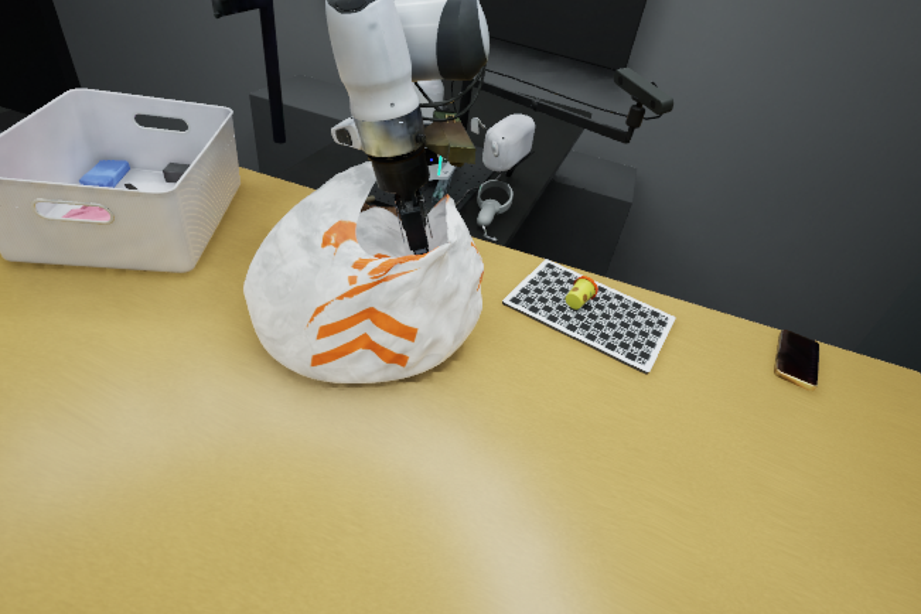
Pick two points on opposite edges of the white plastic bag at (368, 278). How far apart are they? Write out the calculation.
Physical size ≈ 34.1 cm
Endpoints: (257, 334), (467, 229)
Size in pixels = √((467 - 257)² + (334 - 229)²) = 235 px
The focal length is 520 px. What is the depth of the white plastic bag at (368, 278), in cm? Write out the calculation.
Depth = focal length × physical size / size in pixels = 520 × 34.1 / 235 = 75.5 cm
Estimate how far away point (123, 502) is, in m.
0.581
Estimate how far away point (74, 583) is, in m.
0.514
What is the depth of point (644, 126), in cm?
241.5
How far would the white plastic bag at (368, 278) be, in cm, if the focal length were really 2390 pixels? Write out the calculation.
Depth = focal length × physical size / size in pixels = 2390 × 34.1 / 235 = 346.8 cm
